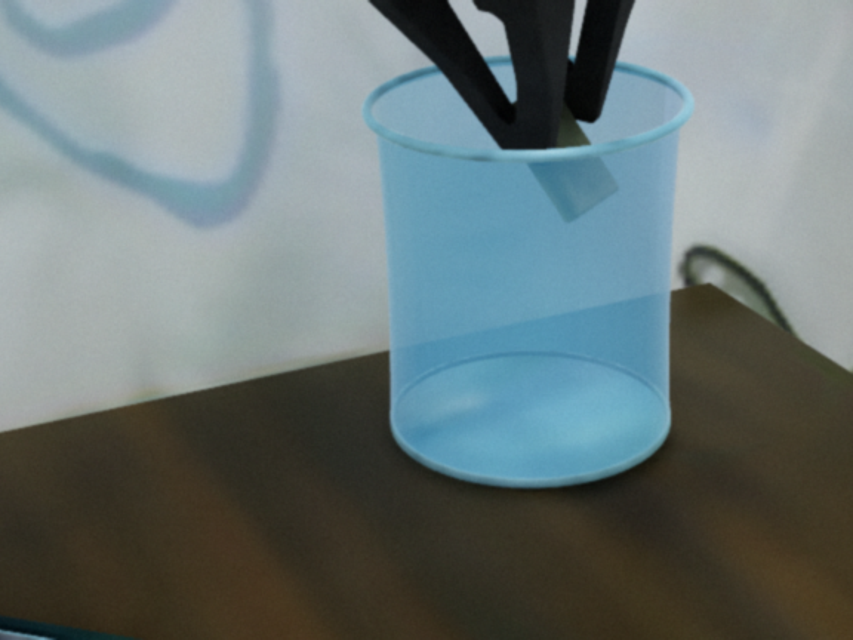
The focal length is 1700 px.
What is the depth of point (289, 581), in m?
0.420
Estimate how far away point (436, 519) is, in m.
0.445
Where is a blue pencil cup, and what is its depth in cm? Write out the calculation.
Location: (526, 356)
Endpoints: (388, 279), (670, 272)
Size in pixels = sqrt((670 - 388)**2 + (279 - 272)**2) = 282 px
True size ~ 7.6 cm
Depth = focal length * true size / size in pixels = 1700 * 7.6 / 282 = 45.8 cm
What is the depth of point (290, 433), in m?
0.491
